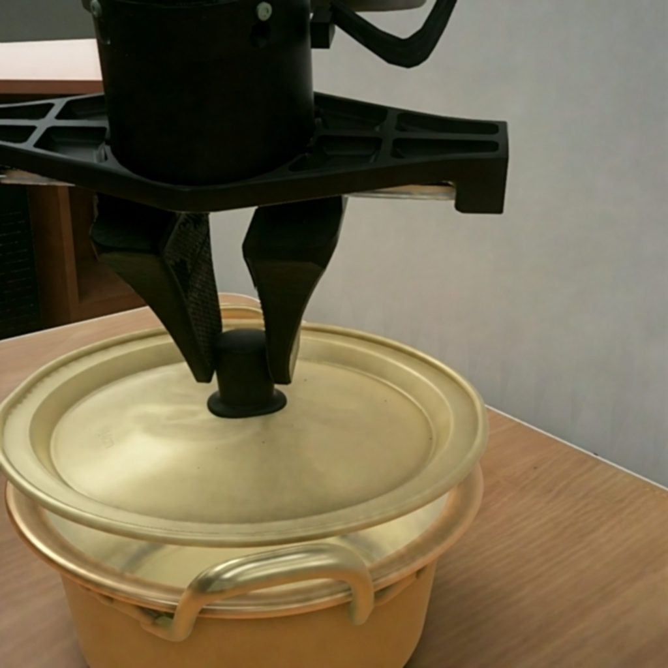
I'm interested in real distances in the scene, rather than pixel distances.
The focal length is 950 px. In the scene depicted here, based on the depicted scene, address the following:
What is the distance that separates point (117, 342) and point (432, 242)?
22.6cm

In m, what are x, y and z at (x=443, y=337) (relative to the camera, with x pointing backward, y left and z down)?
(-0.559, -0.065, 0.002)

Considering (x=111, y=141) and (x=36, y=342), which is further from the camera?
(x=36, y=342)

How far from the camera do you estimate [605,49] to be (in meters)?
0.431

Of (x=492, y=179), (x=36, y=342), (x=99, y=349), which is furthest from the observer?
(x=36, y=342)

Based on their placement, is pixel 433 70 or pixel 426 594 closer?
pixel 426 594

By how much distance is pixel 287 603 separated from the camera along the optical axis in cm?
26.3

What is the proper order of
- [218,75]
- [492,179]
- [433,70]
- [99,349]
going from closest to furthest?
[218,75], [492,179], [99,349], [433,70]

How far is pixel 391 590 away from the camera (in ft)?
0.956

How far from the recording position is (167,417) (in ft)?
1.049

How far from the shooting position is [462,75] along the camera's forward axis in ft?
1.648

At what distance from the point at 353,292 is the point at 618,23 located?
252 millimetres

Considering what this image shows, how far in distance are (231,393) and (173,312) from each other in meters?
0.039

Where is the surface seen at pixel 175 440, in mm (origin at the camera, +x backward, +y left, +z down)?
(-305, 51, 34)

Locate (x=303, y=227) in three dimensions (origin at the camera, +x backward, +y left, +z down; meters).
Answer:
(-0.267, 0.009, -0.030)

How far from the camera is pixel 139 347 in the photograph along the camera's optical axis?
383mm

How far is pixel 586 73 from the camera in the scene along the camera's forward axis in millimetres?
441

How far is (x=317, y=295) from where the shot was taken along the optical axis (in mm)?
650

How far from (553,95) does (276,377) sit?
0.230 m

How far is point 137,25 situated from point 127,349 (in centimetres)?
17.8

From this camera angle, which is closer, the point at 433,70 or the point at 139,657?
the point at 139,657

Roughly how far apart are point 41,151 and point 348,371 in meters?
0.155

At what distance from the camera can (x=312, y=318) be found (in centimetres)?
66.0
